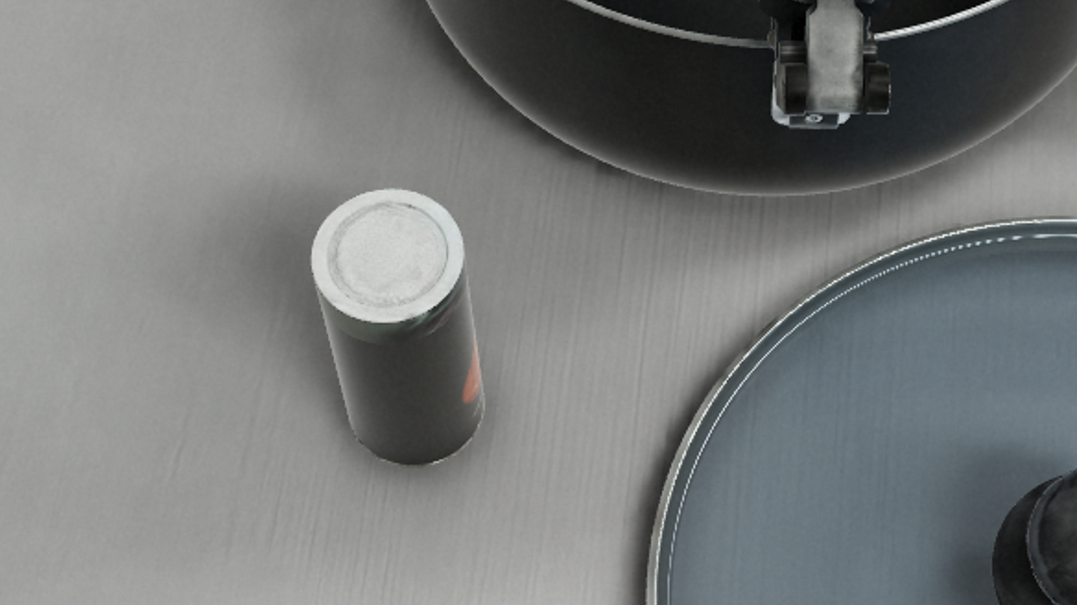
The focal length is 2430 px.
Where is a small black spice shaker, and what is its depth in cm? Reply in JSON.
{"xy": [439, 403], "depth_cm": 67.9}
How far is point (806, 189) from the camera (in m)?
0.722
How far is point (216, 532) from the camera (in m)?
0.703
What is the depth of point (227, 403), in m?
0.723
